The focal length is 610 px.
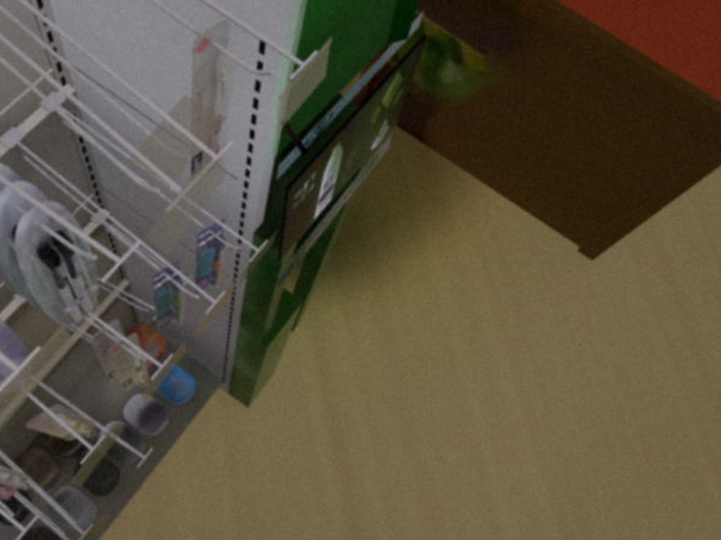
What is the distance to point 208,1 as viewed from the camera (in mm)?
512

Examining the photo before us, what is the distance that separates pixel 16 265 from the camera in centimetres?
50.1

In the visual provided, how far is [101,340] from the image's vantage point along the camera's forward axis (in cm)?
72.1

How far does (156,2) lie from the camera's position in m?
0.55

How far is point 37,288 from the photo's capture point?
1.668ft

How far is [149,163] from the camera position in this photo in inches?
17.18

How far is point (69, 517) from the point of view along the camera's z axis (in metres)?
0.88

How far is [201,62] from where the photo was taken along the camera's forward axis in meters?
0.56

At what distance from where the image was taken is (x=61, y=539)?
1348 millimetres
